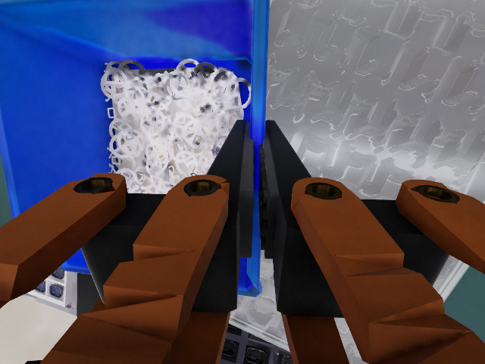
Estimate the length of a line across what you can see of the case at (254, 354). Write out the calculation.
Real size ≈ 5.1 cm
Endpoints: (245, 353), (265, 357)
Apparent size = sqrt((265 - 245)^2 + (357 - 353)^2) = 20 px
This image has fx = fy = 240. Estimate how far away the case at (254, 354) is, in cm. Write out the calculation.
Distance = focal length * real size / apparent size = 240 * 5.1 / 20 = 61.2 cm
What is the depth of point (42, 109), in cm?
11.5
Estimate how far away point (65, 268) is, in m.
0.135
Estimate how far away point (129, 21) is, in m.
0.099
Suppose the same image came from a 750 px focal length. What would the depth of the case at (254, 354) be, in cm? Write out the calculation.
Distance = focal length * real size / apparent size = 750 * 5.1 / 20 = 191.2 cm
